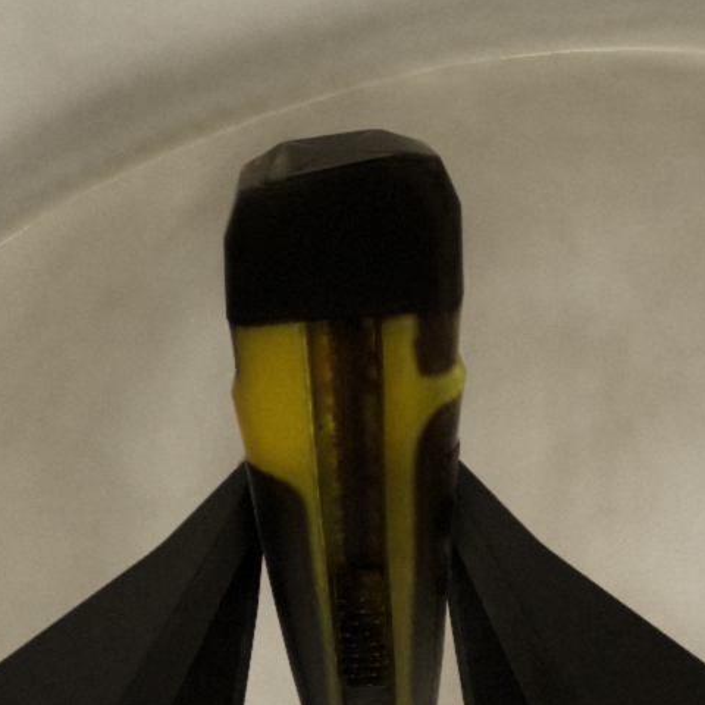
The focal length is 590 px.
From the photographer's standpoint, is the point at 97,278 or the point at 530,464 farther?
the point at 530,464

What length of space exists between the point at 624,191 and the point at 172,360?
106 millimetres

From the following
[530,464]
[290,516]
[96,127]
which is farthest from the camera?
[530,464]

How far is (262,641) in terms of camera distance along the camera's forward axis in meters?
0.216

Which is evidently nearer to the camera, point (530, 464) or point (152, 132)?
point (152, 132)

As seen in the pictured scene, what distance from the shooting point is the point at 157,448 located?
0.160 meters

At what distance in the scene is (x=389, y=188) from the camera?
66mm

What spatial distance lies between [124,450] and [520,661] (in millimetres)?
117

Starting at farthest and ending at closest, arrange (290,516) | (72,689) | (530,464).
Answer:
(530,464), (290,516), (72,689)

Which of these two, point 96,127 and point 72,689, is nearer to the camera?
point 96,127

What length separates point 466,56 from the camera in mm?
32

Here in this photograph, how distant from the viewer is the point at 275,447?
85mm

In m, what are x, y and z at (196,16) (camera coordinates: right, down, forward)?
(-0.007, -0.015, 0.025)

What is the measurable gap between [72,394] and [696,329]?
14.1 centimetres

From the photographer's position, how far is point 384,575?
108 mm

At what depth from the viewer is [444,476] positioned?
0.093 meters

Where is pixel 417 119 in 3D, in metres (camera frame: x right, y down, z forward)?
(0.011, -0.041, 0.102)

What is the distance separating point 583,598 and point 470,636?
1.36 inches

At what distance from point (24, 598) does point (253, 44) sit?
0.161 metres

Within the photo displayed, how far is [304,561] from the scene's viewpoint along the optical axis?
0.324 feet

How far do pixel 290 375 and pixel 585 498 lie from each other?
145 mm

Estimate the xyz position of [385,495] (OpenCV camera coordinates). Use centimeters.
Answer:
(0.5, 2.2, 9.3)

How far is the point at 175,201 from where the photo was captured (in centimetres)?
10.5
